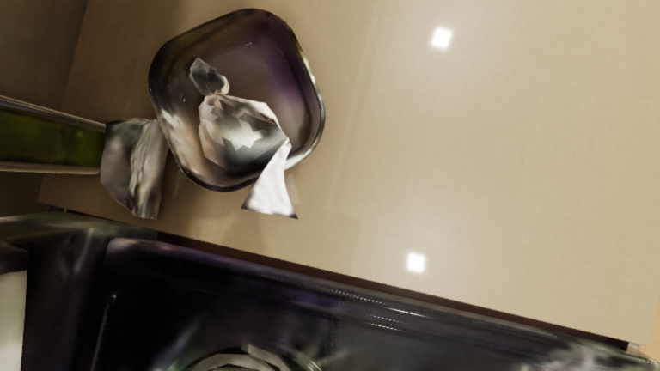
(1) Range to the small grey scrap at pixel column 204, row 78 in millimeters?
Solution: That's 299 mm.
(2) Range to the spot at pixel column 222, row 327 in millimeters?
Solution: That's 362 mm.
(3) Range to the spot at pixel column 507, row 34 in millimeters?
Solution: That's 370 mm.
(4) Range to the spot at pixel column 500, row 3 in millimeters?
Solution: That's 369 mm.
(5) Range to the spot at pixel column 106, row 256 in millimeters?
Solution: That's 352 mm.
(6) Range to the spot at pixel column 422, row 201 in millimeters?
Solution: That's 366 mm.
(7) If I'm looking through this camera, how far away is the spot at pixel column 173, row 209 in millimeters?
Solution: The depth is 357 mm.
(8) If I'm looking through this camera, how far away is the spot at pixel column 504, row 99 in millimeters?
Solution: Estimated at 370 mm.
